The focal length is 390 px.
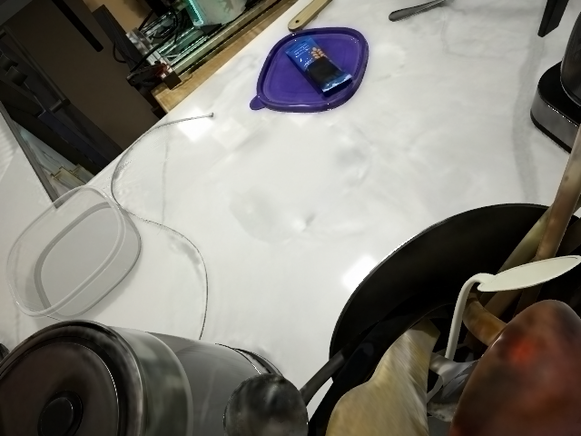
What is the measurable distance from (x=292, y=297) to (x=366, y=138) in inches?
9.27

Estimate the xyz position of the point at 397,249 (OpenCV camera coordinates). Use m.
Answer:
(0.077, 0.023, 0.280)

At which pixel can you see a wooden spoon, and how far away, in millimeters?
(316, 7), 668 millimeters

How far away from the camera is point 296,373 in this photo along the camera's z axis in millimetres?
416

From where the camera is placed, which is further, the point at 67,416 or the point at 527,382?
the point at 67,416

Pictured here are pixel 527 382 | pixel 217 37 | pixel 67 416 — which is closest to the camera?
pixel 527 382

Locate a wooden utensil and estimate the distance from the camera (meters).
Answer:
(563, 200), 0.247 meters

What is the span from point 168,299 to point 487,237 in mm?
382

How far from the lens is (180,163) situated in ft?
2.00

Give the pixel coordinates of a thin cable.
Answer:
(211, 115)

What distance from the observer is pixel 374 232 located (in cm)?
46.2

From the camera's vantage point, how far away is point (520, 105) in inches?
18.88

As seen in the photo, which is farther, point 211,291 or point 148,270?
point 148,270

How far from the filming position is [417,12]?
1.969 feet

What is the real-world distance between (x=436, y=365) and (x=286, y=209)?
0.29 metres

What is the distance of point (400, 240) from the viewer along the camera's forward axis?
1.470 ft

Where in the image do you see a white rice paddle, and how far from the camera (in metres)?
[511, 278], 0.276 metres

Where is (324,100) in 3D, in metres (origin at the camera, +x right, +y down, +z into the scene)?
(0.051, -0.174, 0.575)

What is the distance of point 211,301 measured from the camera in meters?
0.49

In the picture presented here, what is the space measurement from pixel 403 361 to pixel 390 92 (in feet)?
1.35

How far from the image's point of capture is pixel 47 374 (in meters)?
0.23

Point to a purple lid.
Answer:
(277, 74)

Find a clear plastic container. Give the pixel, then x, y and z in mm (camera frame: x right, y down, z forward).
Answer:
[70,250], at (-337, 49, 593)
